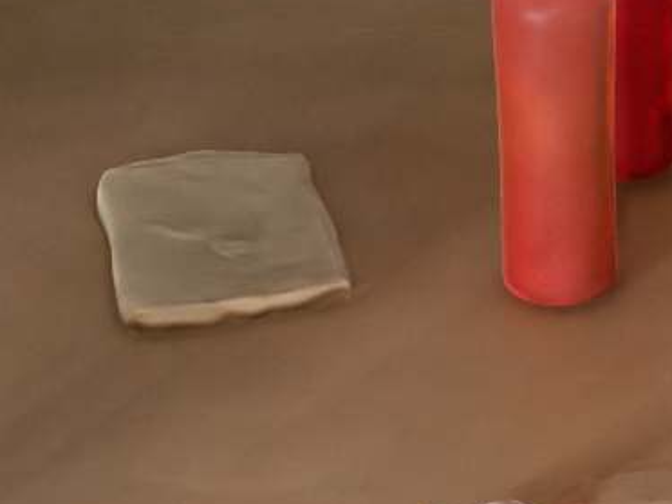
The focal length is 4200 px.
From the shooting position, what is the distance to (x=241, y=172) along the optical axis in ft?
8.359

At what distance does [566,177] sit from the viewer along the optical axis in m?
2.367

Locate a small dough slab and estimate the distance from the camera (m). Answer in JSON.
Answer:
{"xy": [212, 261], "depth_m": 2.447}

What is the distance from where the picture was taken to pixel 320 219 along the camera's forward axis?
2489 millimetres

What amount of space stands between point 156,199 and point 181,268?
0.299 ft

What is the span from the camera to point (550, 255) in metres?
2.390

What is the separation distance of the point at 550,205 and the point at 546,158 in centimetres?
3.0

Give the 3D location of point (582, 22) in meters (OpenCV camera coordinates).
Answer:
(0.137, -0.127, 2.323)

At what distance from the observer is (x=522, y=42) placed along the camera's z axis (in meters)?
2.331

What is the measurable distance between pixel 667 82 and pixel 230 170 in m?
0.270

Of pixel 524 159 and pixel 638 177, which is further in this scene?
pixel 638 177

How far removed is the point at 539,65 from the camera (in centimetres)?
233.4

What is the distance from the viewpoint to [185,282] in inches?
95.44

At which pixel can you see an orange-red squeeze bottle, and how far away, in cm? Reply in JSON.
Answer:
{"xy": [571, 102], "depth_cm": 234.5}

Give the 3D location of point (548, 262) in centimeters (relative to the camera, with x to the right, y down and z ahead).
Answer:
(12.1, 0.6, 239.2)

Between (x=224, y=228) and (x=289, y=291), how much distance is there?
0.294 feet

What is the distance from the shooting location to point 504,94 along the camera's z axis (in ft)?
7.744

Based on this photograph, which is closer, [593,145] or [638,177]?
[593,145]
